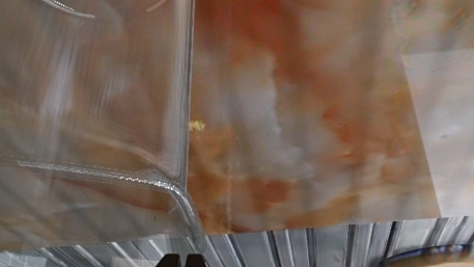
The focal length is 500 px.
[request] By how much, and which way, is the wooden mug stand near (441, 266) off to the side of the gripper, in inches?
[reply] right by 8.7 inches
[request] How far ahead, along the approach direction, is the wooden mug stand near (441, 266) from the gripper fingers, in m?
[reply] 0.241 meters
